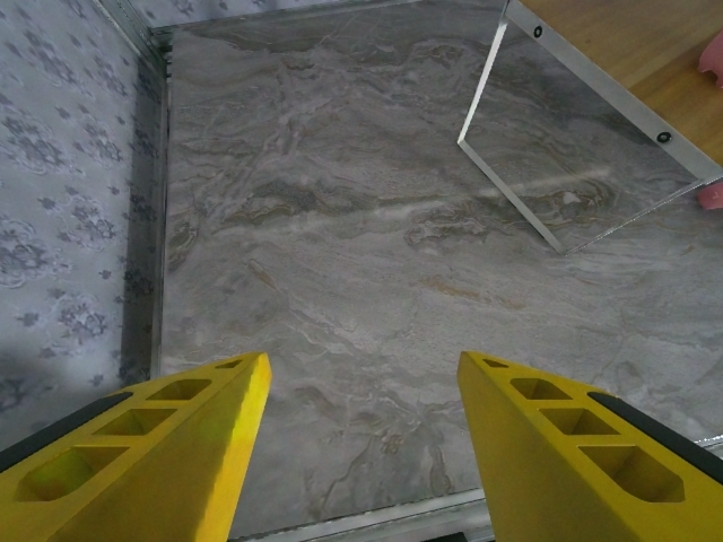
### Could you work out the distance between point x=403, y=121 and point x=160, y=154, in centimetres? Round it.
39 centimetres

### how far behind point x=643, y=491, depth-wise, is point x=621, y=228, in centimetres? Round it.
28 centimetres

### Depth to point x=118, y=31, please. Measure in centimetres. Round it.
41 centimetres

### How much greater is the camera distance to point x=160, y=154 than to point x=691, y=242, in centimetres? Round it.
13 centimetres

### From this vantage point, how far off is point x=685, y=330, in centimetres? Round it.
28 centimetres

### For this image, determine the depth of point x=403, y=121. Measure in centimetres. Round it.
38 centimetres

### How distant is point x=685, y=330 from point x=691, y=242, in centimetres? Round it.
11 centimetres

